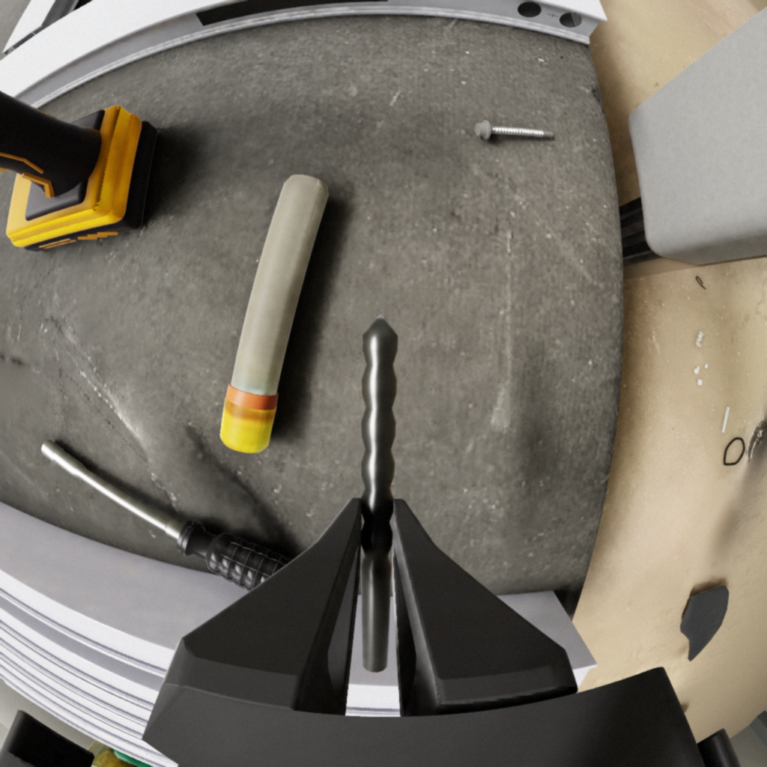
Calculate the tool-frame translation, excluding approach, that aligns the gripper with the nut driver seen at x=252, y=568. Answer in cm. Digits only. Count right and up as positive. (-7.7, -9.8)
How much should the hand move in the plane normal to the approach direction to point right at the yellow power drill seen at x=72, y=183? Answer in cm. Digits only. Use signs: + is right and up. (-17.3, 13.1)
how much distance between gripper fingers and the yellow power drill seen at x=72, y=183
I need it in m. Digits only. 0.232
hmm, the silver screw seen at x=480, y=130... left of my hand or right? right
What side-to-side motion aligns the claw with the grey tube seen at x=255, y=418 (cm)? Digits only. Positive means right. -6.4
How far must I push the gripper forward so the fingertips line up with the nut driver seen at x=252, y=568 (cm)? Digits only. 5.1
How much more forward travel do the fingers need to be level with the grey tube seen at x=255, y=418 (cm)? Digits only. 7.6
